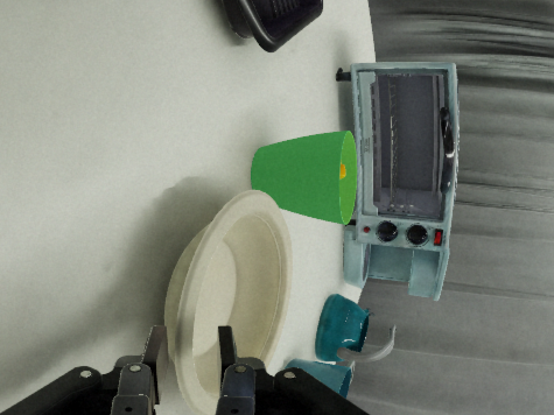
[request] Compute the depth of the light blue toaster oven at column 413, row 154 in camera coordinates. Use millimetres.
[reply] Roughly 564mm
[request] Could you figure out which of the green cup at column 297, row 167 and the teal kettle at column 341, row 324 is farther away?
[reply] The teal kettle
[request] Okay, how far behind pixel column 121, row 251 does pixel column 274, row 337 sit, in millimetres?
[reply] Roughly 112mm
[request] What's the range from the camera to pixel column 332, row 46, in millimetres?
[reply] Roughly 566mm
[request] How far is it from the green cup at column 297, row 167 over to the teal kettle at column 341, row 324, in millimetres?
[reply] Roughly 373mm
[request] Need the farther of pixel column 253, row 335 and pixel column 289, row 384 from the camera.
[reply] Pixel column 253, row 335
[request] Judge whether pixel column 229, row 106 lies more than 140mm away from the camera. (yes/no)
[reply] Yes
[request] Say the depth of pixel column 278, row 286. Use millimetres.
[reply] Roughly 295mm
